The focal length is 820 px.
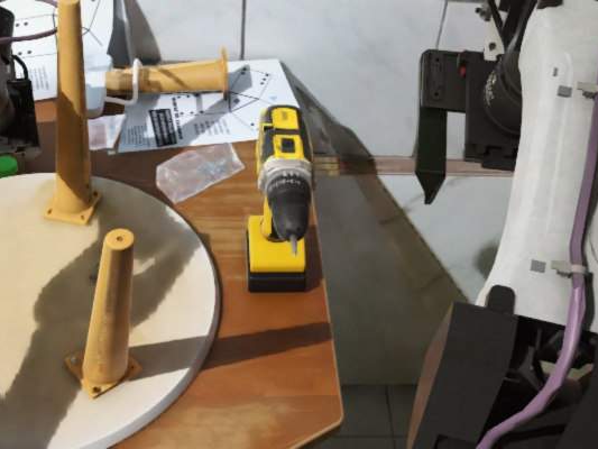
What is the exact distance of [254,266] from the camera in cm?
97.4

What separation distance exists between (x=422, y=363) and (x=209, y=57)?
84.0cm

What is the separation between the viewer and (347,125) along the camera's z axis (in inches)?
57.82

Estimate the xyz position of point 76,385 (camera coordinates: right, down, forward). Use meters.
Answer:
(-0.237, 0.172, 0.870)

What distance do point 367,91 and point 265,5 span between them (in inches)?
9.65

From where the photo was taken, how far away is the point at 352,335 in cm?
172.5

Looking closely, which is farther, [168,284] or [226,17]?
[226,17]

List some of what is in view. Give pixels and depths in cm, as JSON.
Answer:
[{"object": "green bottle cap", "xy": [7, 170], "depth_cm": 110.3}, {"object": "yellow leg", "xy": [72, 182], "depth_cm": 102.0}]

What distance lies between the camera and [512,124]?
58.7 centimetres

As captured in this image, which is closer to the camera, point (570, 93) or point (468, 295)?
point (570, 93)

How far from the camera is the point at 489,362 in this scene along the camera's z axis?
36.3cm

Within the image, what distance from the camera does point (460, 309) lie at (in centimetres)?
36.8

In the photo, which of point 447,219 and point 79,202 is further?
point 447,219

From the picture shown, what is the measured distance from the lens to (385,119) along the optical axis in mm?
1465

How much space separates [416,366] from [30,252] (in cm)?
103.0

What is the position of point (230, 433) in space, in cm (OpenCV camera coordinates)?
(-7.2, 22.0, 86.1)

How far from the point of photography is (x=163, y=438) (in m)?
0.85

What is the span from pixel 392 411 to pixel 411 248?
0.40m
